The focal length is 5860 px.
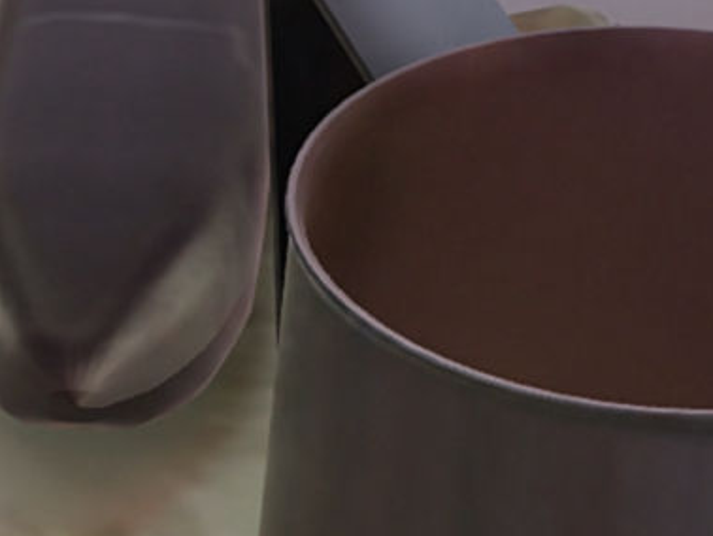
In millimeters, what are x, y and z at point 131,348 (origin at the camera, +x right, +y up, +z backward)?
(-25, -9, -643)

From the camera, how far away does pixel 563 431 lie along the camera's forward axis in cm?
51.3

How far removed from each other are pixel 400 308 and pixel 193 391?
3.25 inches

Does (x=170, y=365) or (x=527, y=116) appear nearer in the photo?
(x=527, y=116)

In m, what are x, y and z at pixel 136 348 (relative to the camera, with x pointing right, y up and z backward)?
(-0.024, -0.009, -0.643)

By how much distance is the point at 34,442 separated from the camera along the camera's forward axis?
0.66 metres

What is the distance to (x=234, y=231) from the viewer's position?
0.66 metres

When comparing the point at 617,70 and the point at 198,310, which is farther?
the point at 198,310

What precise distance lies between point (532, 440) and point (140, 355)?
0.440 ft

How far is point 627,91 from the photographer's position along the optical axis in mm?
573

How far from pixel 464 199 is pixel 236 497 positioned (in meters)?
0.09

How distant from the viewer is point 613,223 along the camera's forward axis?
58.2 cm

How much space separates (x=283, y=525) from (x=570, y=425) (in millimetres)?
42

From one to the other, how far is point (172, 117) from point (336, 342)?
153mm

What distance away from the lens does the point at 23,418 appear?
0.65m

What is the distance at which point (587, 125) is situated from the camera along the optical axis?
22.63 inches

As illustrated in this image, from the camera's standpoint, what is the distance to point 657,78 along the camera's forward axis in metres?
0.57

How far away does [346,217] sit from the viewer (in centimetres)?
56.1

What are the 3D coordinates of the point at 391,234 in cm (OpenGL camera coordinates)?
(0.3, 0.3, -57.0)

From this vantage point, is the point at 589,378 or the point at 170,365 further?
the point at 170,365
